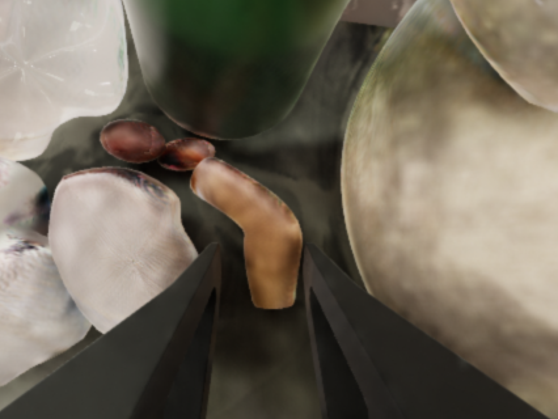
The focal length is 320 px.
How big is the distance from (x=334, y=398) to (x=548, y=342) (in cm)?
5.0

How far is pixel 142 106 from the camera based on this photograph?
130 mm

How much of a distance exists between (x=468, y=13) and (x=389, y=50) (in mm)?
52

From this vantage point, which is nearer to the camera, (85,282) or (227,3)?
(227,3)

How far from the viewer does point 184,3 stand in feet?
0.206

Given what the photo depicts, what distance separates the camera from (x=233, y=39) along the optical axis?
2.83 inches

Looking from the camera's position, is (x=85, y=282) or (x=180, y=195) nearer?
(x=85, y=282)

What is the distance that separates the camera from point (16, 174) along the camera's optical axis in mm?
88

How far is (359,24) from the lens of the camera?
0.530 feet

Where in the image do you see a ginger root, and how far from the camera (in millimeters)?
(211, 174), 114 millimeters

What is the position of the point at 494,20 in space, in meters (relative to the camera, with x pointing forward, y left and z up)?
(0.044, -0.029, 0.026)

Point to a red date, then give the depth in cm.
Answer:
[122, 135], 10.9 cm

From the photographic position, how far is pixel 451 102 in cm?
7.0

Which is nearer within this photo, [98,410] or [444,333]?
[98,410]

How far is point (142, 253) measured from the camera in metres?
0.089

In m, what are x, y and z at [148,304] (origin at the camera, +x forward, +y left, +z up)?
(0.068, 0.029, -0.020)

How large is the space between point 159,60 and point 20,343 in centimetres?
8.8

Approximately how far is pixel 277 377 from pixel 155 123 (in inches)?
4.47

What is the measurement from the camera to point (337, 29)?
15.8 cm
